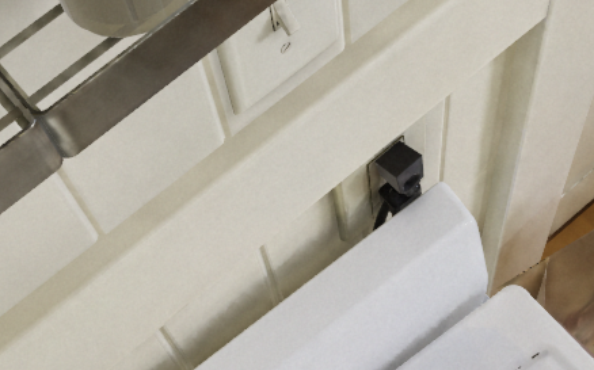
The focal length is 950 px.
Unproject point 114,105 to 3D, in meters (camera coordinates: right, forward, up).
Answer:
(-0.051, 0.263, 0.022)

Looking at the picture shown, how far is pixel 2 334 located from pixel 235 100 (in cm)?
16.3

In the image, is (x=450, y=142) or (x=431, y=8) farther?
(x=450, y=142)

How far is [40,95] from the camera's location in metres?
0.269

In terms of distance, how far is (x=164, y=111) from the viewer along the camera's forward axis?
44.0 centimetres

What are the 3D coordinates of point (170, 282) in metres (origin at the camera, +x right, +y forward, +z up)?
(-0.070, 0.525, -0.054)

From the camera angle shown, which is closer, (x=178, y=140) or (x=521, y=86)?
(x=178, y=140)

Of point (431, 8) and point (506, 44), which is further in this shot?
point (506, 44)

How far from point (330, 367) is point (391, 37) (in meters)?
0.244

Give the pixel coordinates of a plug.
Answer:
[392,163]

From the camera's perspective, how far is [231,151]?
49.4 centimetres

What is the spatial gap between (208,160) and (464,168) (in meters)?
0.351

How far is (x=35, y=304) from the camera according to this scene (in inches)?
18.26

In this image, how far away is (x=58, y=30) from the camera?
1.166ft

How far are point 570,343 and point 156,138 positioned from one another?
362mm

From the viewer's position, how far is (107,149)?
0.429m

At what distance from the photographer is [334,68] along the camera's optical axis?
1.681 feet

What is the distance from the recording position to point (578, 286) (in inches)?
36.29
